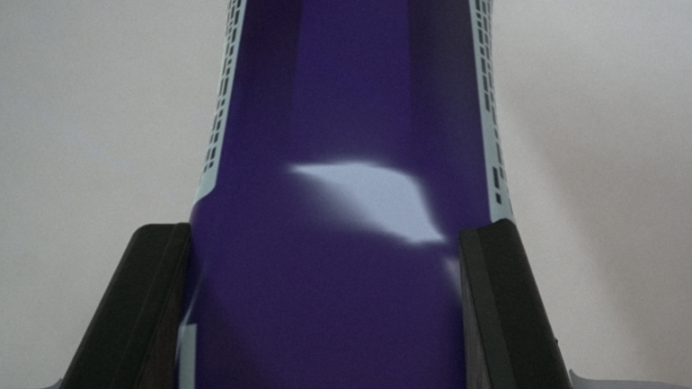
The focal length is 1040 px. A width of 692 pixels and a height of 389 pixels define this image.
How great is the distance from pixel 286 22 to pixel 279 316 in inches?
1.66

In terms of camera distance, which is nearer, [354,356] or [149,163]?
[354,356]

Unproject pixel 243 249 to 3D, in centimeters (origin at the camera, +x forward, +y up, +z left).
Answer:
(9.7, -0.5, 1.0)

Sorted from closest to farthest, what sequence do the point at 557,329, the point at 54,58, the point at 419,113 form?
the point at 419,113, the point at 557,329, the point at 54,58

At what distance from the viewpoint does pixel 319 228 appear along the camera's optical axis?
98 mm

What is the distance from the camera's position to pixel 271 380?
9.0 centimetres

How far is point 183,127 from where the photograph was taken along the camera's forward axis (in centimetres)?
23.1

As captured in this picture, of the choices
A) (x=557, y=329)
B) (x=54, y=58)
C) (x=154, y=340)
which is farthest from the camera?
(x=54, y=58)

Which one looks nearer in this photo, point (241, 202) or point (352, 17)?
point (241, 202)

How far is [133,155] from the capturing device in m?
0.23

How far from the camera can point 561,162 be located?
0.23 m

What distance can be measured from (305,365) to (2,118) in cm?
16.2

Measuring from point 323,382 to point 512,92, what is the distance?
155mm

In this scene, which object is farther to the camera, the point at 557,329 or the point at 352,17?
the point at 557,329

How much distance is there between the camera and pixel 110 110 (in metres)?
0.23

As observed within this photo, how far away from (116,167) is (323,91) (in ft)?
0.41

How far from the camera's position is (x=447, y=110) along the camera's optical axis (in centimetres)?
11.0

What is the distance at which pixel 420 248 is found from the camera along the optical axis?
0.10 meters

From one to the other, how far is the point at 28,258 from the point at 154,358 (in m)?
0.15

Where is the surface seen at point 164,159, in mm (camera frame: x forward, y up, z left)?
(228, 8, 40)

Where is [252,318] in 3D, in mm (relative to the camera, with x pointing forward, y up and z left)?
(93, -11, 8)

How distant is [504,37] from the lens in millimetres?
239
